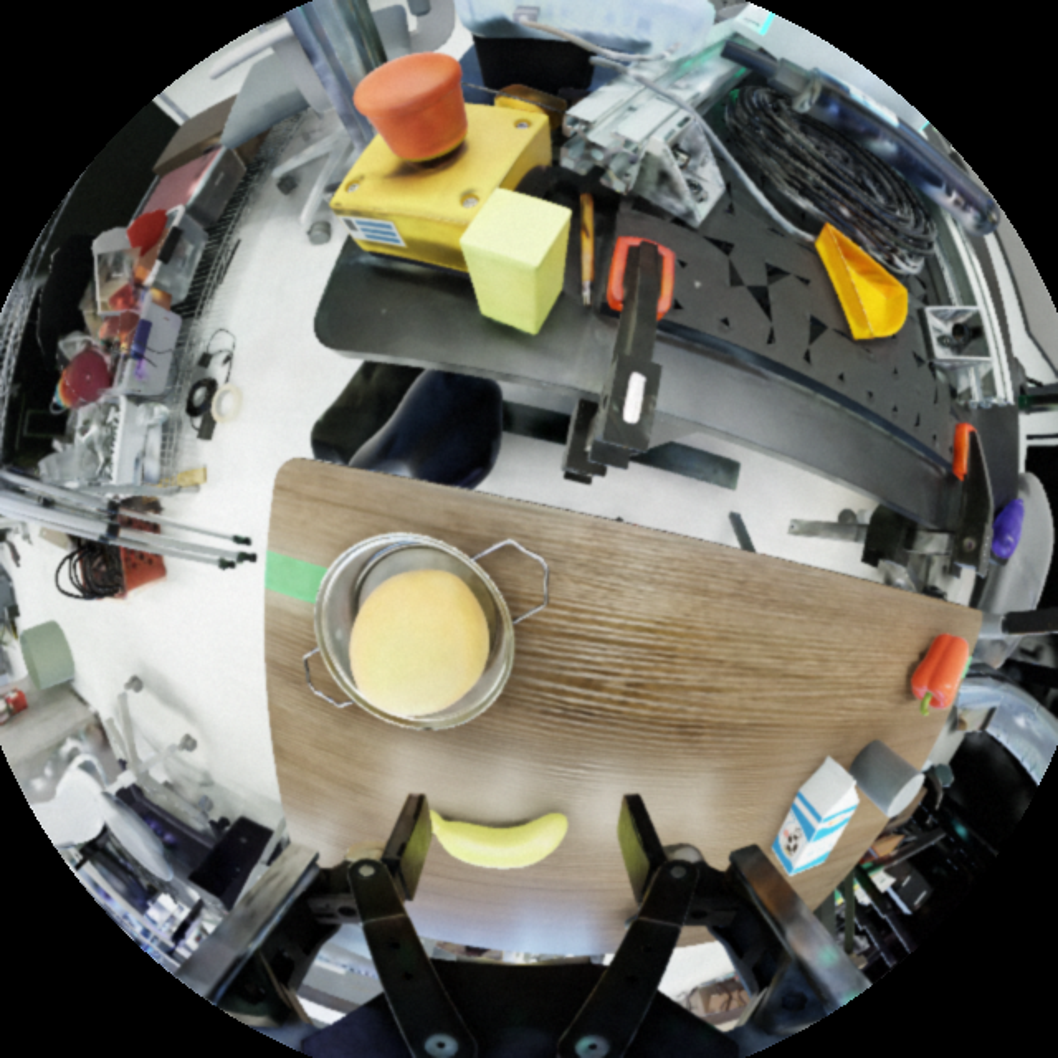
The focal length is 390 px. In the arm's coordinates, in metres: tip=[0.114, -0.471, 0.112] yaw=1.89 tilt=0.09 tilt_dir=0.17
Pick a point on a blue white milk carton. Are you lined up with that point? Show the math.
Blue white milk carton: at (827, 789)
Spot straight below the gripper: (527, 700)
Offset right in the picture ≈ 0.226 m
Offset up in the picture ≈ -0.098 m
Picture right, in the arm's axes = (cos(yaw), sin(yaw)) = (cos(1.89), sin(1.89)) = (-0.314, 0.949)
Picture up, in the arm's axes = (-sin(yaw), cos(yaw)) = (-0.949, -0.314)
Move = offset right · picture right + offset up · picture up = 0.226 · (-0.314, 0.949) + (-0.098) · (-0.949, -0.314) = (0.022, 0.245) m
Target = tip + move = (0.114, -0.471) + (0.022, 0.245) = (0.136, -0.226) m
Distance to move = √(0.022² + 0.245²) = 0.246 m
Lined up (within 0.02 m)? 0.246 ≥ 0.02, so no
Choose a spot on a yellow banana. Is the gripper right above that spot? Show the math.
Yellow banana: at (473, 843)
Spot straight below the gripper: (527, 700)
Offset right in the picture ≈ -0.034 m
Offset up in the picture ≈ -0.102 m
Picture right, in the arm's axes = (cos(yaw), sin(yaw)) = (cos(1.89), sin(1.89)) = (-0.314, 0.949)
Picture up, in the arm's axes = (-sin(yaw), cos(yaw)) = (-0.949, -0.314)
Move = offset right · picture right + offset up · picture up = -0.034 · (-0.314, 0.949) + (-0.102) · (-0.949, -0.314) = (0.107, 0.000) m
Target = tip + move = (0.114, -0.471) + (0.107, 0.000) = (0.221, -0.471) m
Distance to move = √(0.107² + 0.000²) = 0.107 m
Lined up (within 0.02 m)? 0.107 ≥ 0.02, so no
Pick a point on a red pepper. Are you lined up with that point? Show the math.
Red pepper: at (943, 665)
Spot straight below the gripper: (527, 700)
Offset right in the picture ≈ 0.327 m
Offset up in the picture ≈ -0.008 m (measured in the arm's xy plane; from this camera angle, the point appears above the landing spot)
Picture right, in the arm's axes = (cos(yaw), sin(yaw)) = (cos(1.89), sin(1.89)) = (-0.314, 0.949)
Picture up, in the arm's axes = (-sin(yaw), cos(yaw)) = (-0.949, -0.314)
Move = offset right · picture right + offset up · picture up = 0.327 · (-0.314, 0.949) + (-0.008) · (-0.949, -0.314) = (-0.095, 0.313) m
Target = tip + move = (0.114, -0.471) + (-0.095, 0.313) = (0.019, -0.158) m
Distance to move = √((-0.095)² + 0.313²) = 0.327 m
Lined up (within 0.02 m)? 0.327 ≥ 0.02, so no
